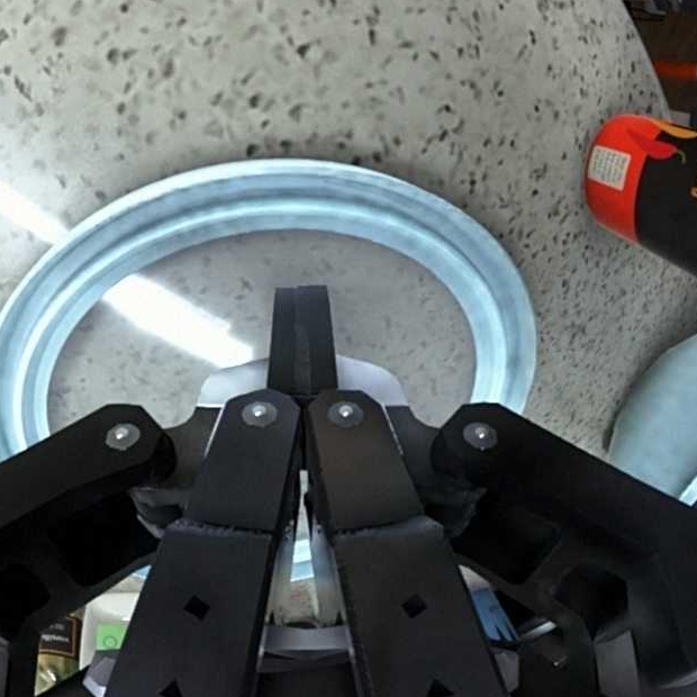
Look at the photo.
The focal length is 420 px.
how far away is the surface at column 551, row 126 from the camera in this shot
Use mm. 109 millimeters.
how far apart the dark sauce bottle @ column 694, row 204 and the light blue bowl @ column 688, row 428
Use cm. 14.9 centimeters.
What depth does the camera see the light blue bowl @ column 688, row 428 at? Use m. 0.174 meters.
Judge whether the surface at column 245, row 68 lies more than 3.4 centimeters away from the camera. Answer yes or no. Yes.
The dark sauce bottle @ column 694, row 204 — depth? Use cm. 8.6 centimeters.
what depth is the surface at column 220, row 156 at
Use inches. 3.3 inches.
